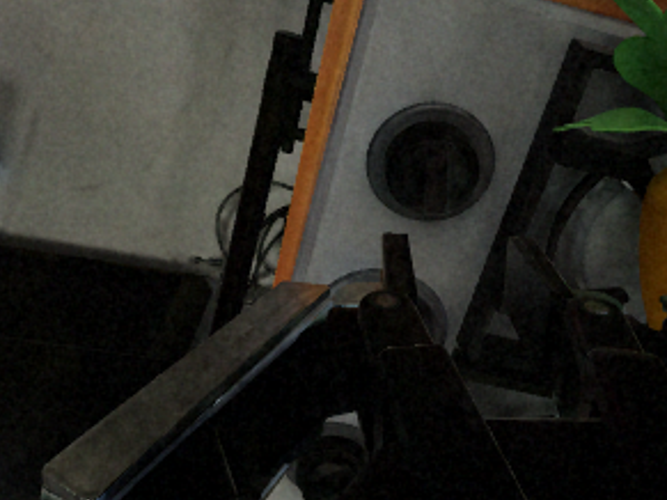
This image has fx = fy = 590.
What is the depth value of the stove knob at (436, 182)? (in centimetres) 20.5
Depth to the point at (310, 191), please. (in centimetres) 25.2
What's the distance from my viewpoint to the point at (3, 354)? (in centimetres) 80.8
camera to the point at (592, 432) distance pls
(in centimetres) 9.8
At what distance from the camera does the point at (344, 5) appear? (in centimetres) 21.0
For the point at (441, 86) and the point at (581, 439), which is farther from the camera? point at (441, 86)
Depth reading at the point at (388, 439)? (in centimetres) 10.6
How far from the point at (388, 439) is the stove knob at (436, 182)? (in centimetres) 11.7
